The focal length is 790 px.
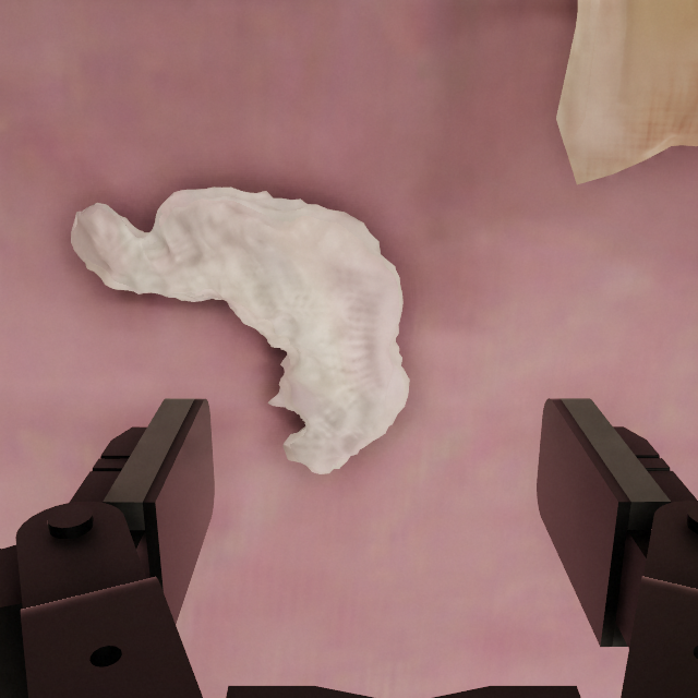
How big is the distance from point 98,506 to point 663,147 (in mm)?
95

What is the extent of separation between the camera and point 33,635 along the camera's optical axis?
0.07 m

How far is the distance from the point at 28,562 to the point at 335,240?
0.08m

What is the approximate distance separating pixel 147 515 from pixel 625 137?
8.8 cm

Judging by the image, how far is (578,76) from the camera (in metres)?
0.12

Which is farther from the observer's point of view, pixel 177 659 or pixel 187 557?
pixel 187 557

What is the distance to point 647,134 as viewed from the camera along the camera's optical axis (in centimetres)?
11.9

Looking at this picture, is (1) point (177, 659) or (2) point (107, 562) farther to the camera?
(2) point (107, 562)

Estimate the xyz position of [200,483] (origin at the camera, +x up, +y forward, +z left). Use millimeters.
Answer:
(-22, 127, 24)

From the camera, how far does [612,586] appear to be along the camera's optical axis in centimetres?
10.3

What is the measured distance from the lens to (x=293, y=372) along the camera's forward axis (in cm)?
15.7

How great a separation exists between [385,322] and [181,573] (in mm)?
61

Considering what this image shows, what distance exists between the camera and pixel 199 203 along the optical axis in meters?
0.14

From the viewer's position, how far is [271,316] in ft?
0.49

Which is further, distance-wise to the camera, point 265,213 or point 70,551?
point 265,213

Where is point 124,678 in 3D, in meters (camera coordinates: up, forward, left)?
(-0.026, 0.062, 0.017)

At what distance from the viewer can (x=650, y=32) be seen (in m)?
0.12
